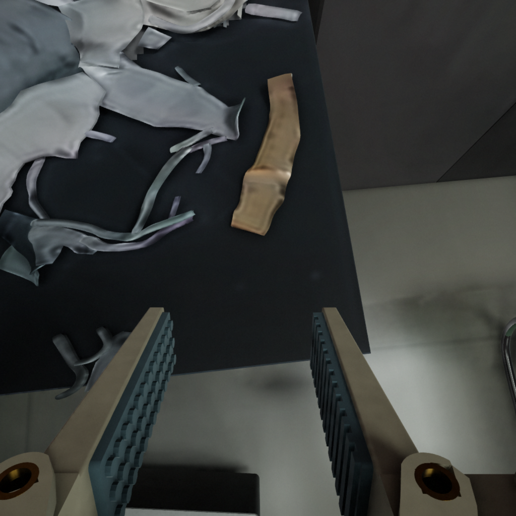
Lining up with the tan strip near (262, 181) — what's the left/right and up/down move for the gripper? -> right 0.3 inches, then up 0.6 inches
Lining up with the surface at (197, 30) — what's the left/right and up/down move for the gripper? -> left 1.8 inches, then up 5.2 inches
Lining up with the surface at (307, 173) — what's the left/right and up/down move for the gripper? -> right 1.8 inches, then up 0.8 inches
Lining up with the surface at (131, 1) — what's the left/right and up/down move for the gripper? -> left 3.9 inches, then up 6.0 inches
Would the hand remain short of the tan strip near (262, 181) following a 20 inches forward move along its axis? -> nope
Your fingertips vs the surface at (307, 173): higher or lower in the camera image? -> lower
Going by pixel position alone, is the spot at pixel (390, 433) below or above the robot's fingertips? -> below
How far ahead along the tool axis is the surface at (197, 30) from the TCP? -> 10.4 inches
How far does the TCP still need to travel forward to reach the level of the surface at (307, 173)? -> 8.2 inches
